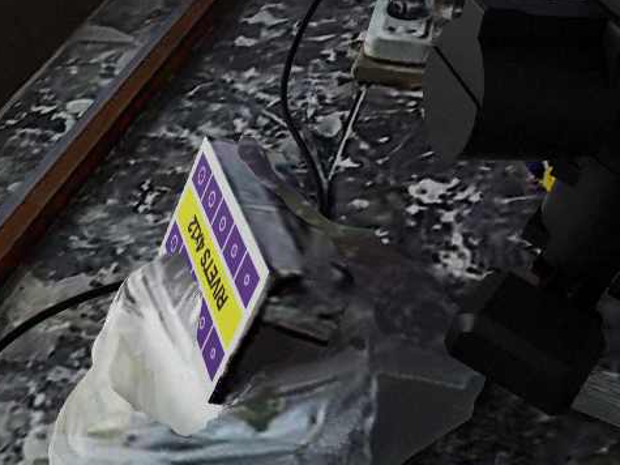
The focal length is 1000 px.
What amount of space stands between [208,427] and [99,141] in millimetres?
366

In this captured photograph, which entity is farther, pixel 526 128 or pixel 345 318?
pixel 345 318

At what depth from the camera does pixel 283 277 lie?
42.0 centimetres

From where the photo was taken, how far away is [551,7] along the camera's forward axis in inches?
15.33

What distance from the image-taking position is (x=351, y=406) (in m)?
0.449

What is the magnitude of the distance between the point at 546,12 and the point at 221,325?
19.4cm

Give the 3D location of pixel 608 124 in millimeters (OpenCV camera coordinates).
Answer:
(118, -42, 394)

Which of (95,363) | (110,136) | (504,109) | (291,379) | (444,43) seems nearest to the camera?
(504,109)

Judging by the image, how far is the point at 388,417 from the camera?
1.520 feet

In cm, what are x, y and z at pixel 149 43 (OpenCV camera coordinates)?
(-14.2, -16.7, 88.0)

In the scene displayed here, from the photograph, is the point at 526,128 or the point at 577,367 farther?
the point at 577,367

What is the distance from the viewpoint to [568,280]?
1.534 feet

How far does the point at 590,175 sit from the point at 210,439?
203 mm

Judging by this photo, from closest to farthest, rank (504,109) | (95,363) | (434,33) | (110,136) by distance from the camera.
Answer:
(504,109) → (95,363) → (110,136) → (434,33)

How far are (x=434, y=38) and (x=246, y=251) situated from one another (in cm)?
48.9

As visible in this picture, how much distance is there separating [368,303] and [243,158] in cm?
9.7

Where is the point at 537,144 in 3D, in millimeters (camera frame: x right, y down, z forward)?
(89, -35, 394)

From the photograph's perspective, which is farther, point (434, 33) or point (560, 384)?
point (434, 33)

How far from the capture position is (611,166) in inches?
16.91

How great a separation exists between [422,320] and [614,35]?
0.161 meters

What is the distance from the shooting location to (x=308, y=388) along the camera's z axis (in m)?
0.443

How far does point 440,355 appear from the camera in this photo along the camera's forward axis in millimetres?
475

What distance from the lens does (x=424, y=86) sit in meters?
0.427
